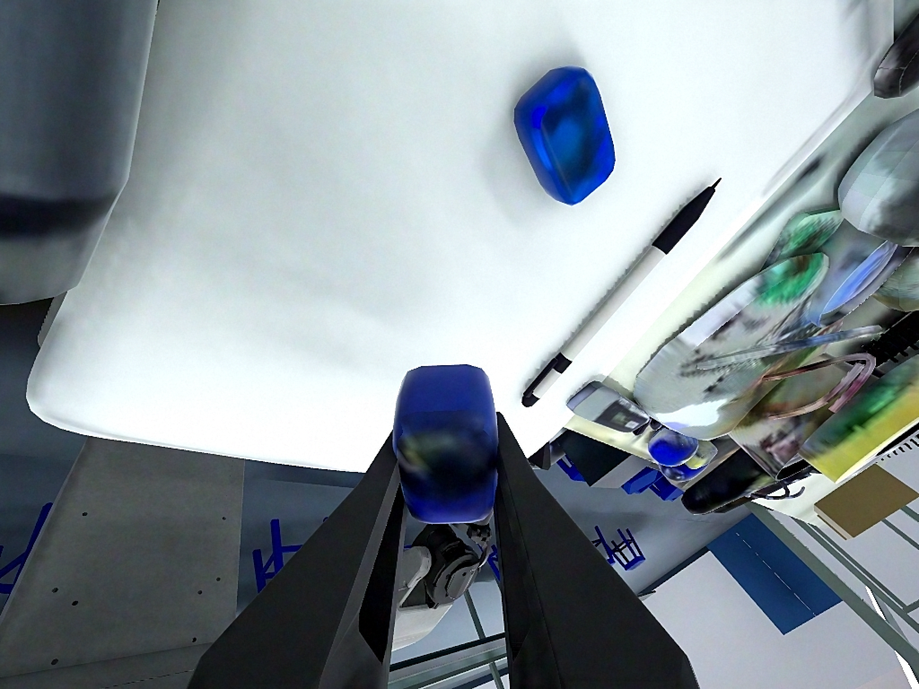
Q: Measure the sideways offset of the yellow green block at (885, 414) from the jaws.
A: right 29.4 centimeters
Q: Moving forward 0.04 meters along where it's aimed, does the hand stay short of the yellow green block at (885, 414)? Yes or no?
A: yes
